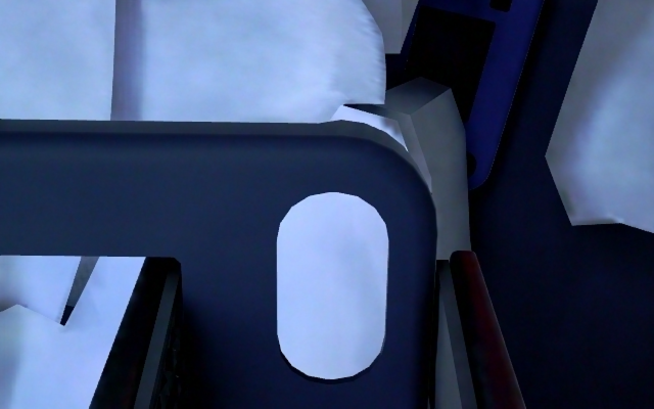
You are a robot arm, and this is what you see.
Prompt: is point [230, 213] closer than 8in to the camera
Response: yes

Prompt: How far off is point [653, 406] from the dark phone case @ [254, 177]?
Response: 15.8in

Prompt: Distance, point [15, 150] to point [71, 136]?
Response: 0.3in

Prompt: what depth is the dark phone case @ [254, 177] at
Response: 4.2in

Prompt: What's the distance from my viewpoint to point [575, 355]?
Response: 16.8in

